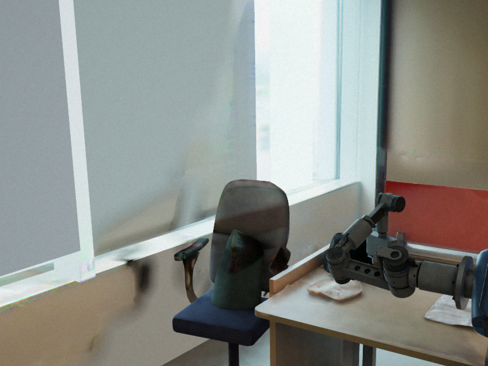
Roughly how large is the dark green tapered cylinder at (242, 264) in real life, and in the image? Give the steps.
Actual size ≈ 37.3 cm
Opposite edges: (233, 310), (249, 234)
Size in the image = √((249 - 233)² + (310 - 234)²) = 78 px
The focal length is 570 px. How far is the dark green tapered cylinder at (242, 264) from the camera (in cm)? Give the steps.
Distance = focal length × actual size / size in the image = 570 × 37.3 / 78 = 272.6 cm
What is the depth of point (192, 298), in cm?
290.2
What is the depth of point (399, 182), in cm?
287.4
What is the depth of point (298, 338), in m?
2.679
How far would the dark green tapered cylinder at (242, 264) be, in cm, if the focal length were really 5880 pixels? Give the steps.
Distance = focal length × actual size / size in the image = 5880 × 37.3 / 78 = 2811.8 cm
